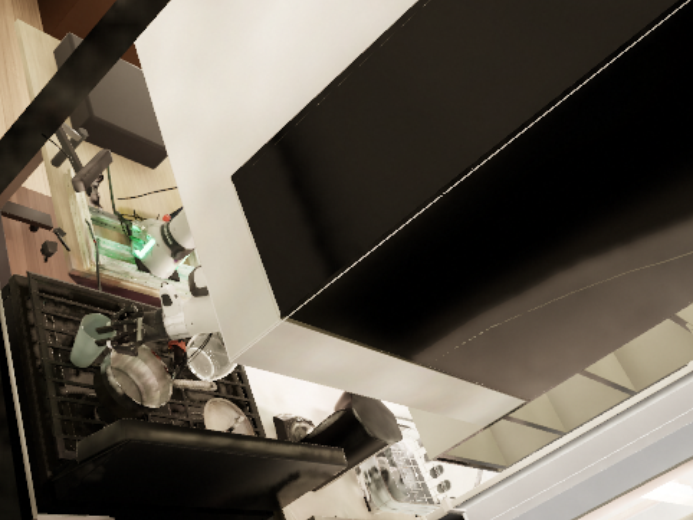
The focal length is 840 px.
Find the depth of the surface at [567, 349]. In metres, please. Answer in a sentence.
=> The surface at [567, 349] lies at roughly 1.87 m from the camera.
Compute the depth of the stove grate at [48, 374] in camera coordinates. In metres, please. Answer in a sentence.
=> The camera sees the stove grate at [48, 374] at a depth of 1.94 m.
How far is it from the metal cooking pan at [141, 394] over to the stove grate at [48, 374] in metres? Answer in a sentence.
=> The segment joining the metal cooking pan at [141, 394] and the stove grate at [48, 374] has a length of 0.28 m.
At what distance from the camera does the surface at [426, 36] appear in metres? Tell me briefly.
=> The surface at [426, 36] sits 1.34 m from the camera.
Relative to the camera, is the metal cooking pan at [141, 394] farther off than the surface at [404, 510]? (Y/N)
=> N.
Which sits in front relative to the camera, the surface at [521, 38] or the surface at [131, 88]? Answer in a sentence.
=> The surface at [521, 38] and the surface at [131, 88] differ in depth, and the closer of them is the surface at [521, 38].
